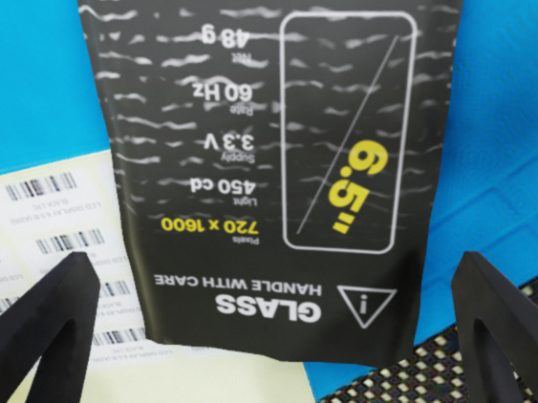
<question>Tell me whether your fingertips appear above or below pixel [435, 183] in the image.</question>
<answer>below</answer>
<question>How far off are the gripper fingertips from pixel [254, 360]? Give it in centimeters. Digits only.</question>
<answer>6.6</answer>
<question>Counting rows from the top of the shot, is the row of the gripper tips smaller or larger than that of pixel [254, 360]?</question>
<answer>smaller</answer>
